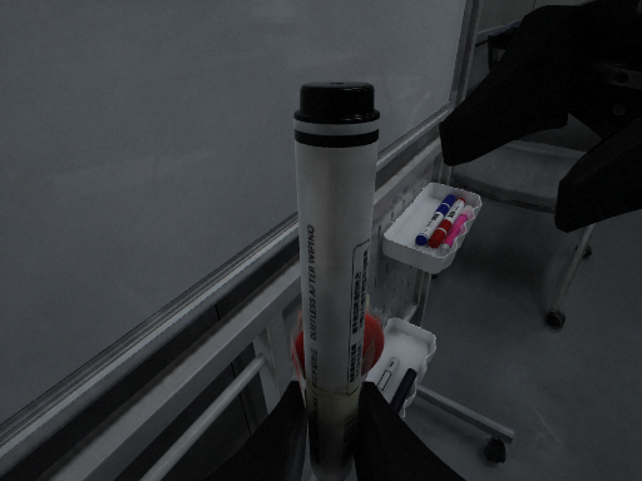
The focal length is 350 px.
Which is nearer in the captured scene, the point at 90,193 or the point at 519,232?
the point at 90,193

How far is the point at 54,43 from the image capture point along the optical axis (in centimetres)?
11.3

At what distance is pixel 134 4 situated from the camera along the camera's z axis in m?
0.130

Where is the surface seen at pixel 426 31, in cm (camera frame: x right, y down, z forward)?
(11.3, -22.3, 37.3)

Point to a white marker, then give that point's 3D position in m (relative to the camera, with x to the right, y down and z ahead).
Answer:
(317,346), at (-0.001, 0.025, 0.081)

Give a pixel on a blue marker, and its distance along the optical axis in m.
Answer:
(440, 209), 0.532 m

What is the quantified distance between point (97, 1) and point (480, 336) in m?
1.274

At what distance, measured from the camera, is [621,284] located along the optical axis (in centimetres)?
135.2

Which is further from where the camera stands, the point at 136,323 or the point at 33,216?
the point at 136,323

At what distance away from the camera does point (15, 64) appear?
107mm

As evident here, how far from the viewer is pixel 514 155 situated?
4.167 ft

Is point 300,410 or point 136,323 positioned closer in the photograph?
point 300,410

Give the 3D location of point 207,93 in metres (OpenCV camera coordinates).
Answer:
(-0.054, -0.070, 0.167)

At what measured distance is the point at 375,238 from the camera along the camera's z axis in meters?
0.445

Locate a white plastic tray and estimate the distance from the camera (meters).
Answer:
(413, 221), 0.536 meters

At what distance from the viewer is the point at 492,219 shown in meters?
1.782

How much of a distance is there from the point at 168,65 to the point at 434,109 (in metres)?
0.407

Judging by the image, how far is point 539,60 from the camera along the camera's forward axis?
14.5cm

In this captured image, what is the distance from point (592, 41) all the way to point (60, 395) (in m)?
0.280

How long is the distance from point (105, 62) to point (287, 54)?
10.7 cm
